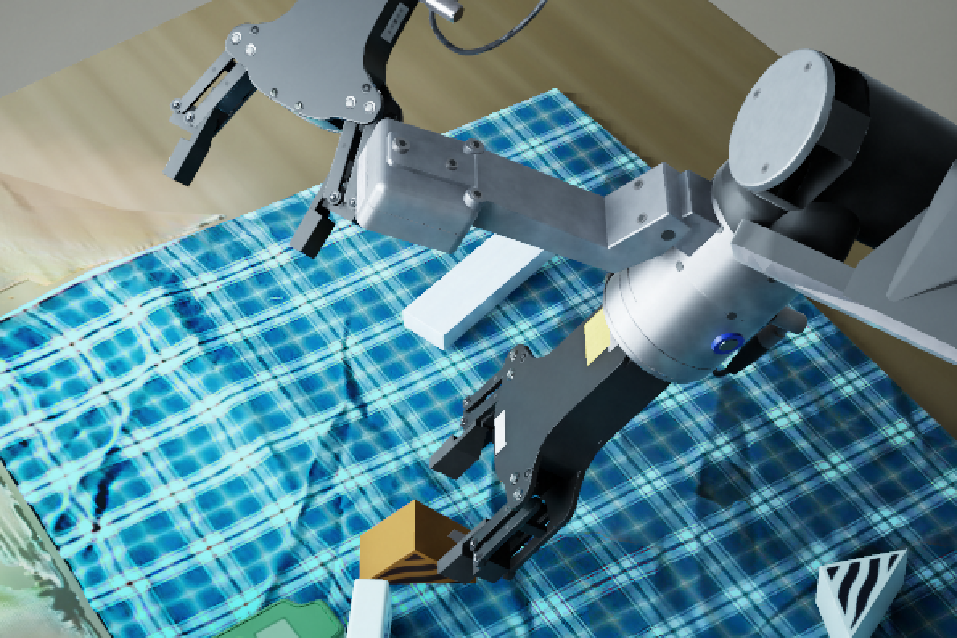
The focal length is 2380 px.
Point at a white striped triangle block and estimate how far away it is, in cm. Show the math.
Pixel: (864, 606)
Edge pixels: (817, 607), (898, 590)
Apparent span = sqrt((898 - 817)**2 + (607 - 590)**2) = 83 px
Real span ~ 3.8 cm
Distance from the camera = focal length * real span / apparent span = 2380 * 3.8 / 83 = 109.0 cm
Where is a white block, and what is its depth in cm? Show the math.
Pixel: (433, 317)
Edge pixels: (457, 265), (493, 306)
Apparent span = sqrt((493 - 457)**2 + (306 - 265)**2) = 55 px
Real span ~ 2.9 cm
Distance from the camera = focal length * real span / apparent span = 2380 * 2.9 / 55 = 125.5 cm
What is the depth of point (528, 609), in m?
1.078
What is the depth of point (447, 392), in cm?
117.8
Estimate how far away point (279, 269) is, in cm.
124.9
